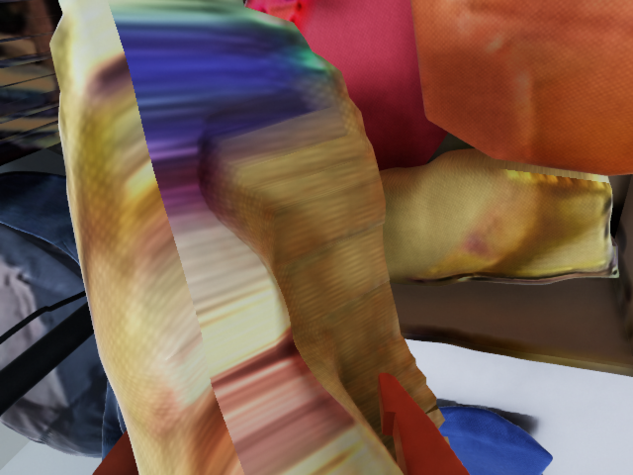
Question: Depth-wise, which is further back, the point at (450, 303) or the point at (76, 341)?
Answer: Given the point at (450, 303) and the point at (76, 341), the farther one from the lens is the point at (76, 341).

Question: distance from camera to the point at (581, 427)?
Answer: The distance from the camera to the point at (581, 427) is 230 mm.

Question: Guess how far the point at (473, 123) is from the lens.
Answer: The picture puts the point at (473, 123) at a depth of 107 mm.

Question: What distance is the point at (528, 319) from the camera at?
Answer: From the lens, the point at (528, 319) is about 143 mm away.

